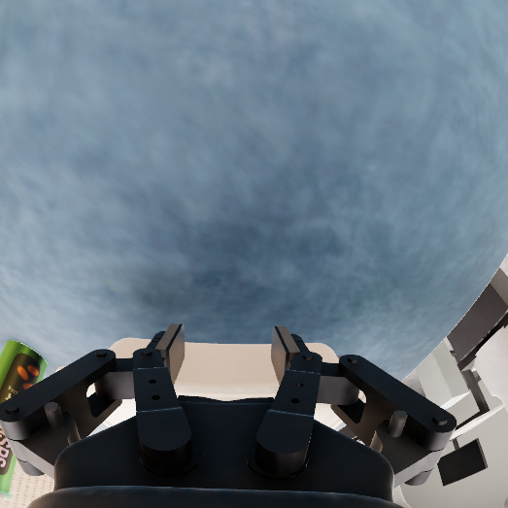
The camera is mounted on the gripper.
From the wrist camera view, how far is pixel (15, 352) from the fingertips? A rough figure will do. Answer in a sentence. The gap from the gripper tips to pixel (15, 352) is around 31cm.
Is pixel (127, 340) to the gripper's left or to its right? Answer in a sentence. To line up with pixel (127, 340), the gripper must shift left.
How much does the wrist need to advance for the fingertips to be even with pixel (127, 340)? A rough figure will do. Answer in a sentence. Measured along the approach axis, the fingertips are short of pixel (127, 340) by 2cm.
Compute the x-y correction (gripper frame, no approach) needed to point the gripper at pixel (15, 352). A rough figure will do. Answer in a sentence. The in-plane displacement from the gripper axis to pixel (15, 352) amounts to 27cm left and 9cm down.
